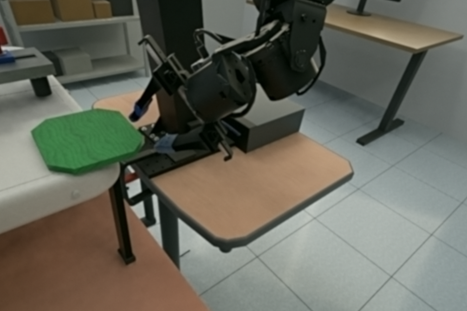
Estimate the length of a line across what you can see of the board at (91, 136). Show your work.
Physical size: about 12.1 cm
Opposite edges: (40, 153), (132, 124)
Apparent size = sqrt((132 - 40)^2 + (153 - 124)^2) = 96 px
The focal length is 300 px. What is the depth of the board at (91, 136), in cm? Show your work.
Distance from the camera = focal length * physical size / apparent size = 300 * 12.1 / 96 = 37.8 cm
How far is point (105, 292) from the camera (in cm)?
47.2
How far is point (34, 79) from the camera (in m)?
0.46
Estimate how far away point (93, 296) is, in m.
0.47
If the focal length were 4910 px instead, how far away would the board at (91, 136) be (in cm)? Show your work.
Distance from the camera = focal length * physical size / apparent size = 4910 * 12.1 / 96 = 618.9 cm
